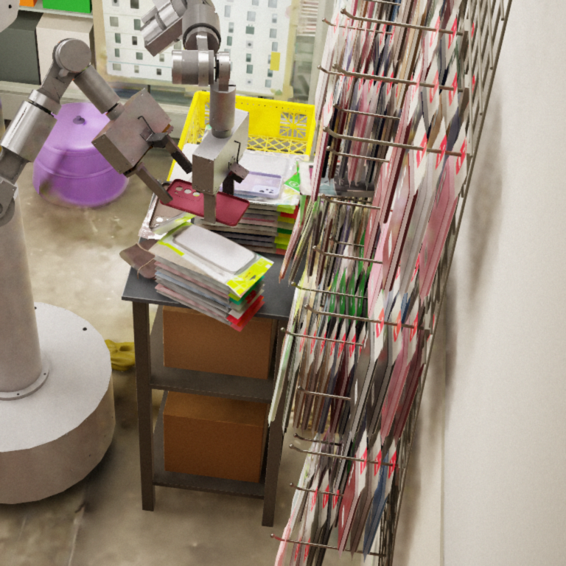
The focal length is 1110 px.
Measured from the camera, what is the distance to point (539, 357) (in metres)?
0.901

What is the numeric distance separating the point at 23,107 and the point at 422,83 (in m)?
0.939

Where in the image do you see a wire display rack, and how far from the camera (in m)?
[471, 42], 1.342 m

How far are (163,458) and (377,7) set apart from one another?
1.308 metres

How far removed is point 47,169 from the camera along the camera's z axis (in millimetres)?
3656

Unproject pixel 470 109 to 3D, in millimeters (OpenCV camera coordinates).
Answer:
(210, -194, 1241)

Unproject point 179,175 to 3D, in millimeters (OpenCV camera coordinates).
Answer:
(-243, -253, 2601)

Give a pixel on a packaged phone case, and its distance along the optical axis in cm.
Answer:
(208, 254), 219.7 cm

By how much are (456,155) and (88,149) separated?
250.4 cm

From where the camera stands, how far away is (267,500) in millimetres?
2803

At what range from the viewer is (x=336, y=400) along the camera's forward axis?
189.7 cm

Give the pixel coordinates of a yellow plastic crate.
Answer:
(267, 121)

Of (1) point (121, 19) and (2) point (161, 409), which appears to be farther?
(1) point (121, 19)

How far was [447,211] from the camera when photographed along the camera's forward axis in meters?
1.247

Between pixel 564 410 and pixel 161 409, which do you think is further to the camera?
pixel 161 409

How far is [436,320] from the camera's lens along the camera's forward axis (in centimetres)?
135.6

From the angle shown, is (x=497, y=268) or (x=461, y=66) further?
(x=461, y=66)

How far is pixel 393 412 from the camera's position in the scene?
1.527 meters

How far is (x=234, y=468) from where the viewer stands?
2.787 metres

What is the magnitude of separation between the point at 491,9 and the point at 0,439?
74.41 inches
